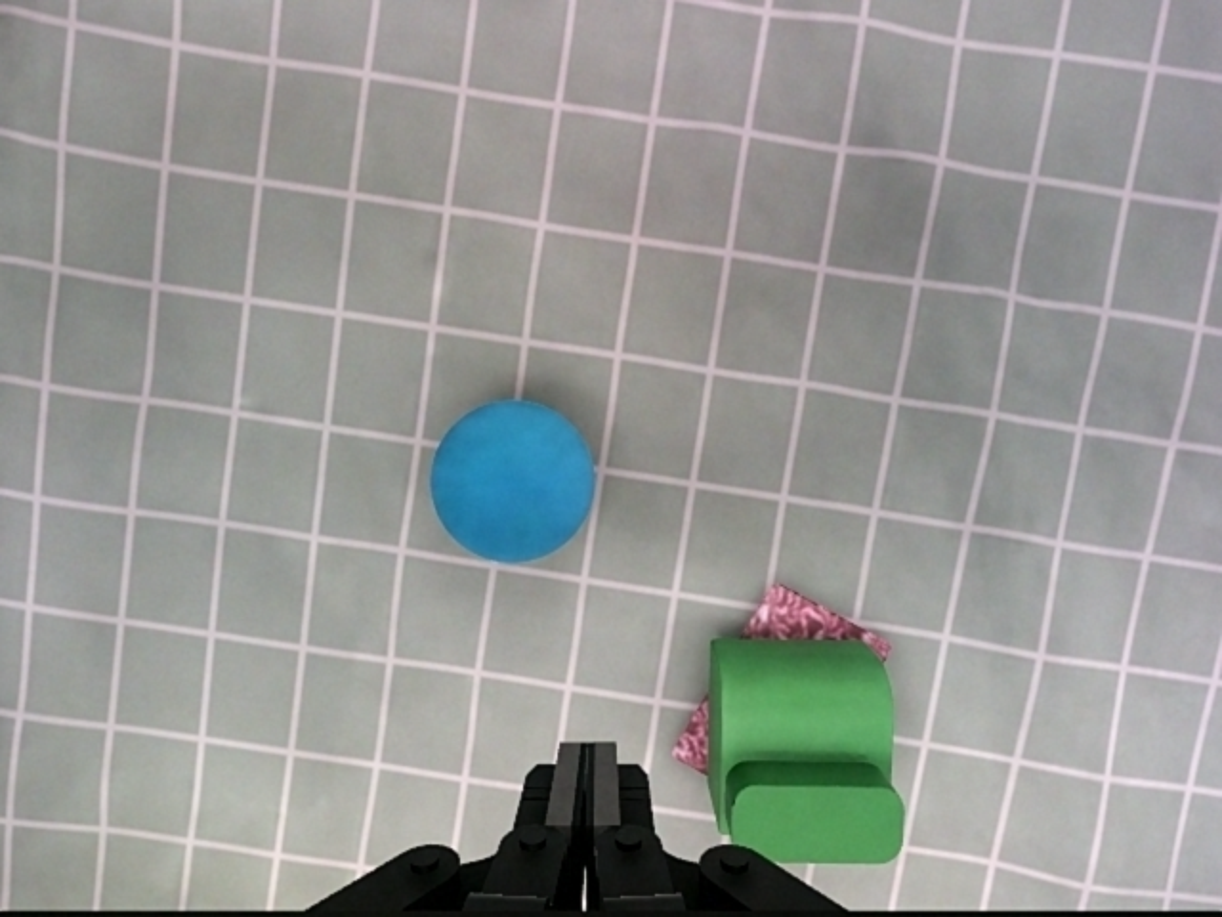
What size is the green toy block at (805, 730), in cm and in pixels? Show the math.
True size ≈ 7.9 cm
Edges: (805, 640), (805, 863)
Size in pixels = 863 - 640 = 223 px
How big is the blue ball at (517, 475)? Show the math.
True size ≈ 5.8 cm
Edges: (454, 539), (570, 423)
Size in pixels = √((570 - 454)² + (539 - 423)²) = 164 px
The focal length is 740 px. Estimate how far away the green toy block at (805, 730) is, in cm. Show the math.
Depth = focal length · true size / size in pixels = 740 · 7.9 / 223 = 26.2 cm
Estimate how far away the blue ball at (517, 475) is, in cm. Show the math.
Depth = focal length · true size / size in pixels = 740 · 5.8 / 164 = 26.2 cm
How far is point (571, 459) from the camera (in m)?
0.260
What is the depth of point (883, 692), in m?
0.276
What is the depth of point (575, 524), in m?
0.267
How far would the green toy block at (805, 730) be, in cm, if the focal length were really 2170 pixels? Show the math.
Depth = focal length · true size / size in pixels = 2170 · 7.9 / 223 = 76.9 cm
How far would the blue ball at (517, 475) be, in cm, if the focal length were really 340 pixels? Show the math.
Depth = focal length · true size / size in pixels = 340 · 5.8 / 164 = 12.0 cm
